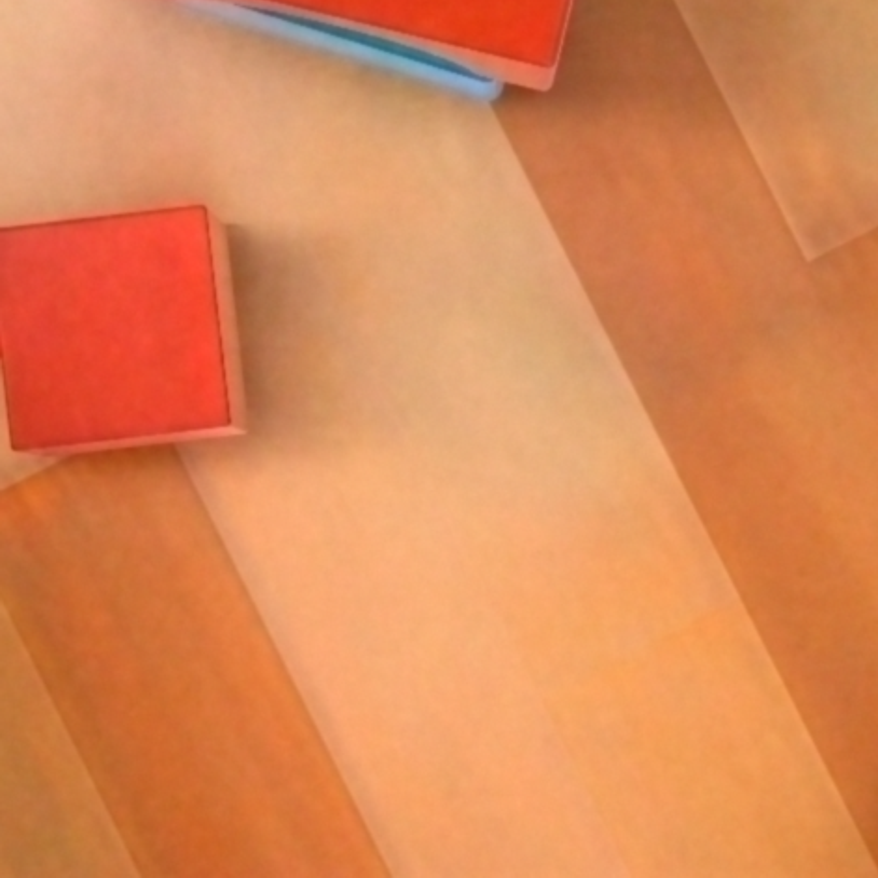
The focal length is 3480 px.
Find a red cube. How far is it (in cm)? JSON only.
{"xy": [112, 370], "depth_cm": 44.7}
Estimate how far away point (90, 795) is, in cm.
47.4
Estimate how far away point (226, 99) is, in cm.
47.9
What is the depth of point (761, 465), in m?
0.481
